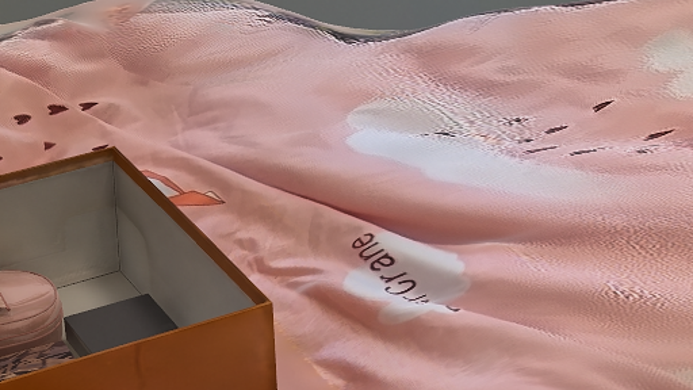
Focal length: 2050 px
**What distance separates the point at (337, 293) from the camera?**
It's roughly 1.59 m from the lens.

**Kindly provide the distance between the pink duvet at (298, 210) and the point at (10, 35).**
0.39 m or so.

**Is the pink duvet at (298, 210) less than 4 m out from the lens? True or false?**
true

